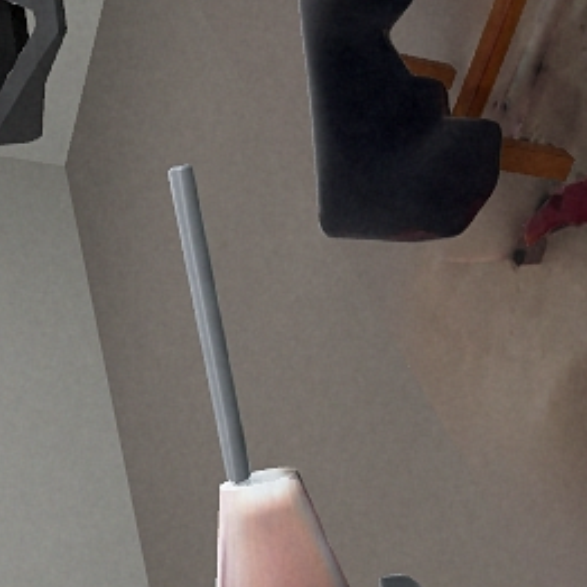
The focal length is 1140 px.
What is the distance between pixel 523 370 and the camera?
160.6 cm

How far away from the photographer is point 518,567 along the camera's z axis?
5.148ft

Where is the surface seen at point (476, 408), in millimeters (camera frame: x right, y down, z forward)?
(267, 167, 1708)

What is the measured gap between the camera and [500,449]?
1.64 metres

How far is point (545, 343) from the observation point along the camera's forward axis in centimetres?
156.3

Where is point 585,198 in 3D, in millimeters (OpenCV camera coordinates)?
(373, -123, 1475)

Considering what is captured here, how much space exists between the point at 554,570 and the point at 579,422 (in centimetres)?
19.0

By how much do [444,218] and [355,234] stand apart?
0.20 meters

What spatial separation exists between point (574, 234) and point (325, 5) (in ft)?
1.48

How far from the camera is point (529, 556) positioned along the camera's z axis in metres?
1.55

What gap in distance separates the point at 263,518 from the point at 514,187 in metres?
1.61

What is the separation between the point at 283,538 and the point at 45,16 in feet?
0.87

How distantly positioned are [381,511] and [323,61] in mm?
829

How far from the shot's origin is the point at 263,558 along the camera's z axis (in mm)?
108

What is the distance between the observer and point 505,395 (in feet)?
5.38

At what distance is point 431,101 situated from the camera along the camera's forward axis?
1.40 m

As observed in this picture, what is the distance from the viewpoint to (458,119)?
4.471 feet

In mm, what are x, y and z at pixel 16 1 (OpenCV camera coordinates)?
(-88, -93, 354)
